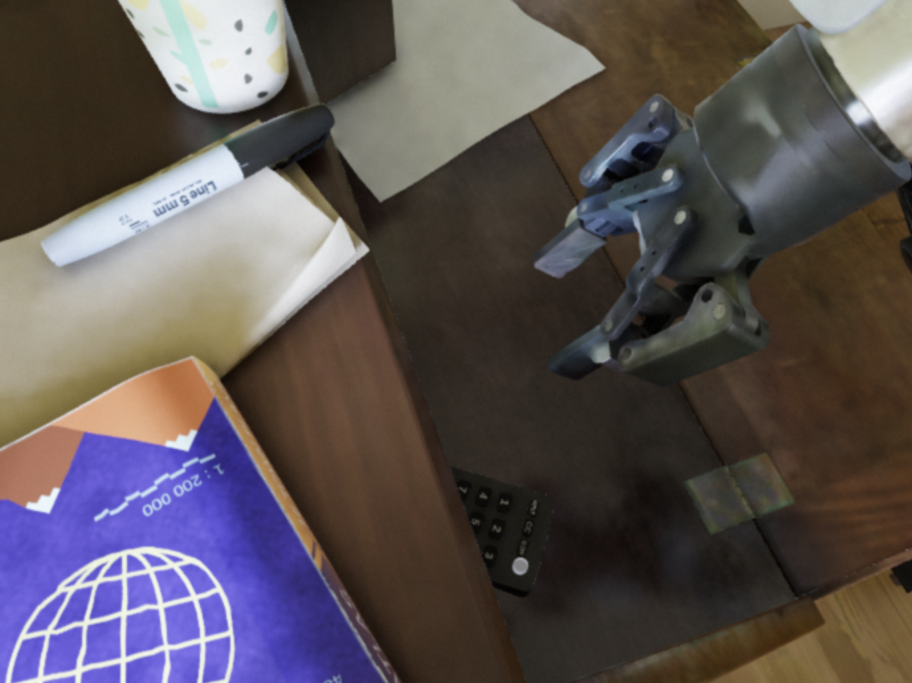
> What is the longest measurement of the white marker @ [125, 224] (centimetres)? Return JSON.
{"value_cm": 8.6}
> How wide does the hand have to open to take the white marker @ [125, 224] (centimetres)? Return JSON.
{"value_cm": 1.7}
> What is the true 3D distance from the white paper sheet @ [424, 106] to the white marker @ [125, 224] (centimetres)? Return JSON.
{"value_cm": 47.6}
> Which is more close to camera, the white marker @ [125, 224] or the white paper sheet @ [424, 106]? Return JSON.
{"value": "white marker"}
